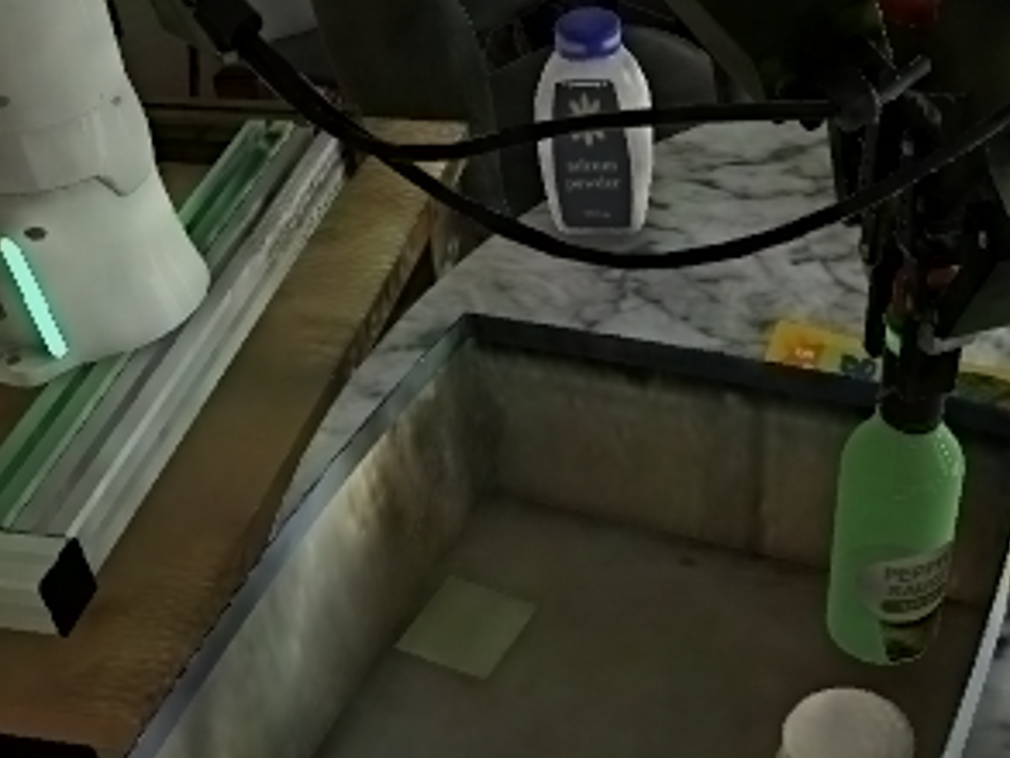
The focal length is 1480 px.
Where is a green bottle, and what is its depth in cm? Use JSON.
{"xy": [901, 621], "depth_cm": 62.1}
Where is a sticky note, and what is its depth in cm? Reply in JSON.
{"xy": [439, 635], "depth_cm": 70.8}
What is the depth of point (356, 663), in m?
0.69
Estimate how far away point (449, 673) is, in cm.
69.3
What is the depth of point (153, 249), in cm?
87.8
